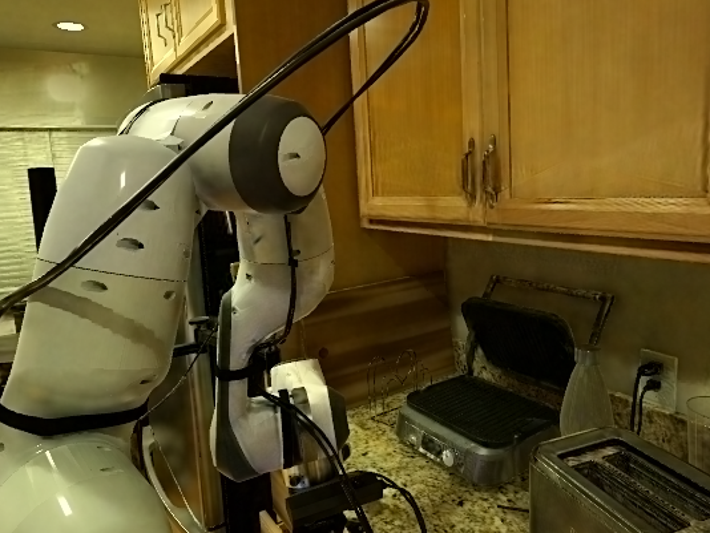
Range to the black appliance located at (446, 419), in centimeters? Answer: 106.5cm
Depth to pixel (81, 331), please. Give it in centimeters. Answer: 34.9cm
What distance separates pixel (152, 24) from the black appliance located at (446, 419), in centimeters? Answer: 165.3cm
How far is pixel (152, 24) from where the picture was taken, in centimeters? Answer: 175.9cm
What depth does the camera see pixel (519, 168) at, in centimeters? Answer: 86.6cm
